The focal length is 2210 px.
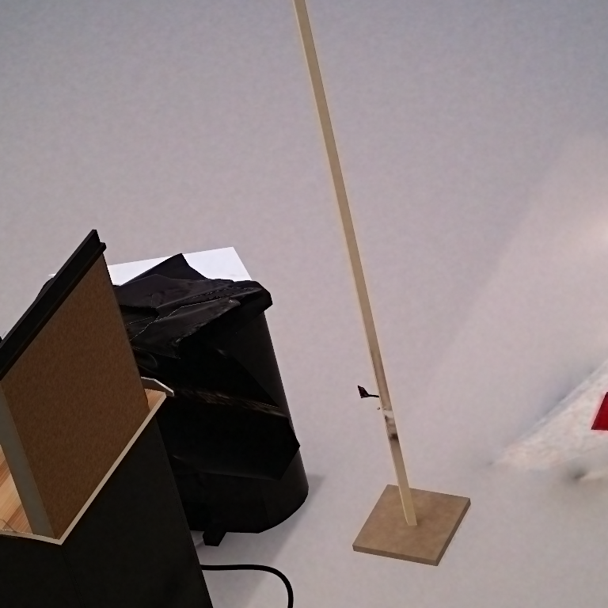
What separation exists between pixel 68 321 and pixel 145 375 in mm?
551

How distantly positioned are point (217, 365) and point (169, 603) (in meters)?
0.45

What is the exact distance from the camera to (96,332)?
12.259 feet

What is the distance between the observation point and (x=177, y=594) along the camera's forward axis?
4106 mm

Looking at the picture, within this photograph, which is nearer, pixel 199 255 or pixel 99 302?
pixel 99 302

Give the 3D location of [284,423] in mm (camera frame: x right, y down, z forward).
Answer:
(-37, 226, 4202)

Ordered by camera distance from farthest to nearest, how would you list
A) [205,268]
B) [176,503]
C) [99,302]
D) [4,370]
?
1. [205,268]
2. [176,503]
3. [99,302]
4. [4,370]

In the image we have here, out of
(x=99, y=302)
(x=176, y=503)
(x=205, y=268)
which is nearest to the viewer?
(x=99, y=302)

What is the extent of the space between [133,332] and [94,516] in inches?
17.88

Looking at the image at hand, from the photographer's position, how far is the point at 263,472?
14.079ft

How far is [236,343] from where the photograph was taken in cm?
417.1

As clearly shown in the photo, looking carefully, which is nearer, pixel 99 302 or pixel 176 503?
pixel 99 302

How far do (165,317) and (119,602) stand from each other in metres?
0.55

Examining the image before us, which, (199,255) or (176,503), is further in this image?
(199,255)

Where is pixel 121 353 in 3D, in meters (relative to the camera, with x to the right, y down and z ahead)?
(-0.315, 0.085, 3.820)

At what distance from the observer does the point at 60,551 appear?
3722mm

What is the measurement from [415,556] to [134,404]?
711mm

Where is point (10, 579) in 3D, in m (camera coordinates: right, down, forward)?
(-0.509, 0.479, 3.840)

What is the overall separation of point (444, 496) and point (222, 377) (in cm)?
55.1

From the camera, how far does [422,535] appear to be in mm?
4307

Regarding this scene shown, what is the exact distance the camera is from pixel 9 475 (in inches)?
152.18

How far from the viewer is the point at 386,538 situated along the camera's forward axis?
431.9 centimetres

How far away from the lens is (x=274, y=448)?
4239 mm
